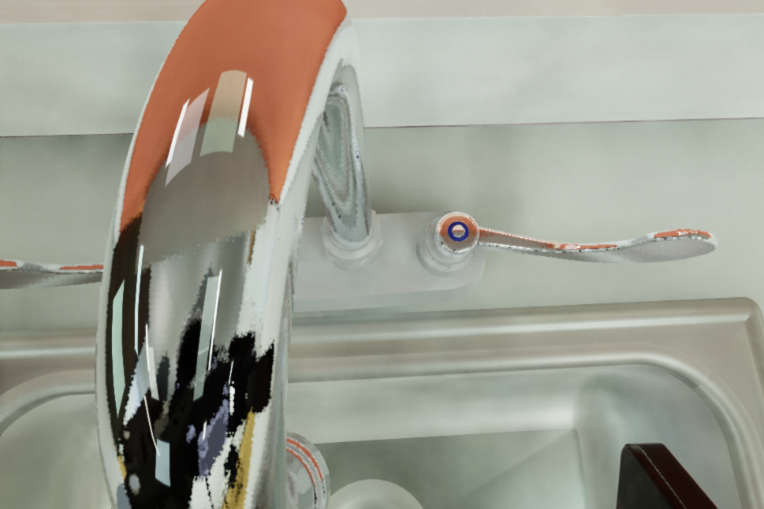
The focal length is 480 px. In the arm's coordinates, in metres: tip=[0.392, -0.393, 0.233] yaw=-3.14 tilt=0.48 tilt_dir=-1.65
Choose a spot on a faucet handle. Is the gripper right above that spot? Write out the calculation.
Faucet handle: at (47, 274)
Spot straight below the gripper: (391, 392)
Error right in the picture ~ -0.144 m
Error up in the picture ~ 0.053 m
Picture right, in the arm's axes = (cos(yaw), sin(yaw)) = (cos(-3.14), sin(-3.14)) = (-1.000, -0.002)
Picture up, in the arm's axes = (-sin(yaw), cos(yaw)) = (0.002, -1.000)
Move = error right * picture right + error up * picture up = -0.144 * (-1.000, -0.002) + 0.053 * (0.002, -1.000) = (0.144, -0.053) m
Goal = tip + move = (0.392, -0.393) + (0.144, -0.053) = (0.536, -0.446) m
Length of the move = sqrt(0.144**2 + (-0.053)**2) = 0.153 m
Lined up (within 0.02 m)? 0.153 >= 0.02, so no
